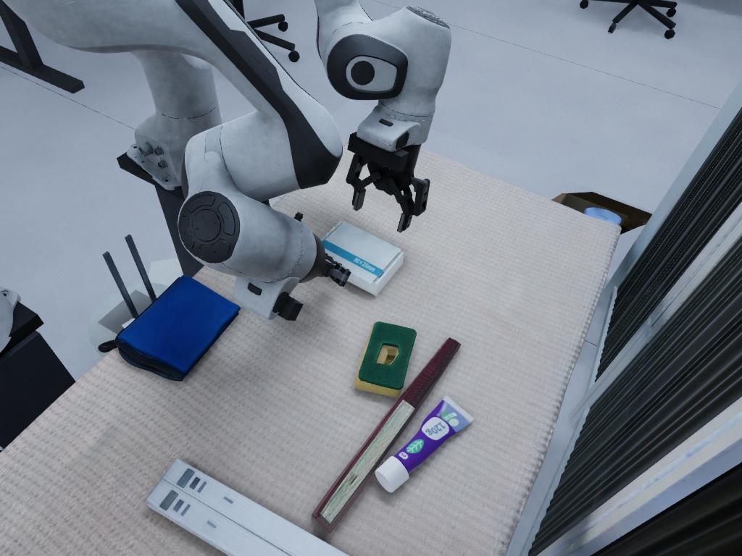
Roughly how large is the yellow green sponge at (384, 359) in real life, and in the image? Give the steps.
Physical span: about 11.0 cm
Edge pixels: (376, 392), (393, 324)
Apparent span = sqrt((393 - 376)^2 + (392 - 324)^2) = 70 px
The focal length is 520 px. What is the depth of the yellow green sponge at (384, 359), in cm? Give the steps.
Distance from the camera = focal length * physical span / apparent span = 520 * 11.0 / 70 = 81.7 cm
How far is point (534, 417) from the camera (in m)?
0.75
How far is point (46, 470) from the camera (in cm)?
66.3
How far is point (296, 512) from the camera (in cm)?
64.9
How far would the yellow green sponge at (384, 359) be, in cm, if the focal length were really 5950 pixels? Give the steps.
Distance from the camera = focal length * physical span / apparent span = 5950 * 11.0 / 70 = 935.0 cm
